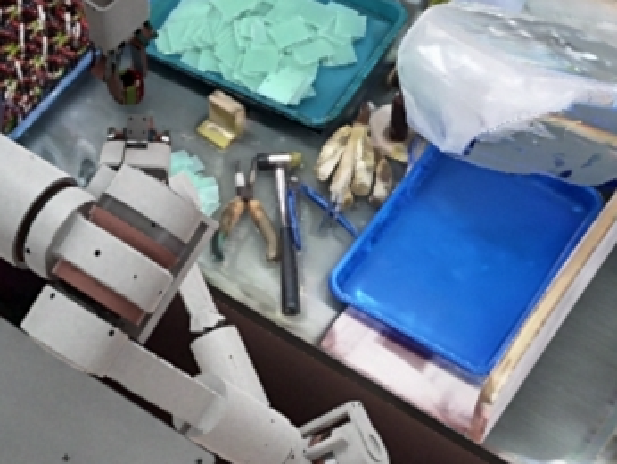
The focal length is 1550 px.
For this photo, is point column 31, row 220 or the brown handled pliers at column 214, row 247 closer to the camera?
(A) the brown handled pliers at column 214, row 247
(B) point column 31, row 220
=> (B)
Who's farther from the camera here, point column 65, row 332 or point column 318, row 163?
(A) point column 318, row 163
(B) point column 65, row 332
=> (A)
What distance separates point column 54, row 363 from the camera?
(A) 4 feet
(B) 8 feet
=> (B)
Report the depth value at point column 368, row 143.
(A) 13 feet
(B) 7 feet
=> (B)
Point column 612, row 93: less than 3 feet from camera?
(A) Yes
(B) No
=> (B)
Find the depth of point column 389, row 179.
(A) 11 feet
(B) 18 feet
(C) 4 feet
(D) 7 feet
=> (D)
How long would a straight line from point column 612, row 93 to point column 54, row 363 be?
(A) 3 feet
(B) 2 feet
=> (A)
